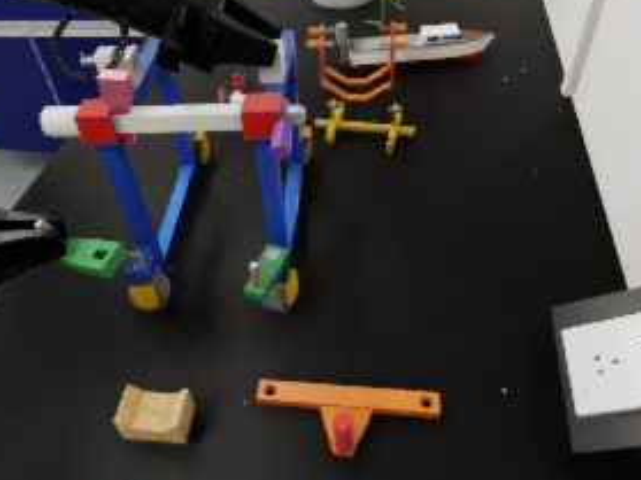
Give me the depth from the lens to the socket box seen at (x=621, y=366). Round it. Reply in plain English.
18in, roughly.
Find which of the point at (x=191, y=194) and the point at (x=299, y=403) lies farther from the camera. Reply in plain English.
The point at (x=191, y=194) is the more distant one.
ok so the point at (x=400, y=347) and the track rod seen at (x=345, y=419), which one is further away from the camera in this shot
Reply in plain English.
The point at (x=400, y=347) is farther.
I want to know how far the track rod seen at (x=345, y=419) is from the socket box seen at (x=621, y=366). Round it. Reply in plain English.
Straight line: 9in.
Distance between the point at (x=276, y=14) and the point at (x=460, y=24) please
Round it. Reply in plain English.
I'd say 14in.
